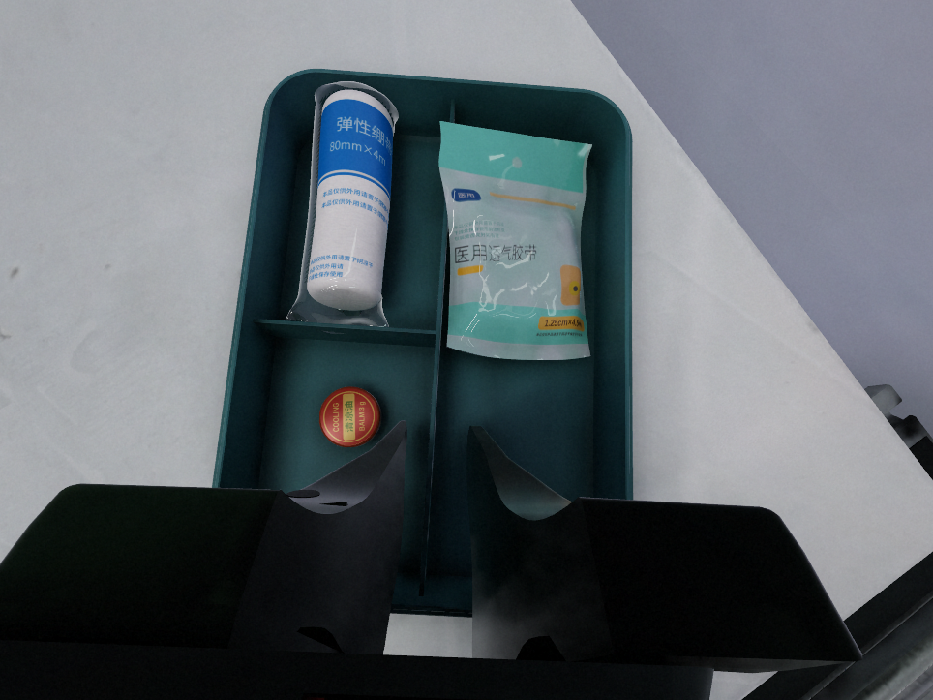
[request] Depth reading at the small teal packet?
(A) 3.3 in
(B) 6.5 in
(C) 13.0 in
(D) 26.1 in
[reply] B
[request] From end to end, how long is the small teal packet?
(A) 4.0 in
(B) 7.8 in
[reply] A
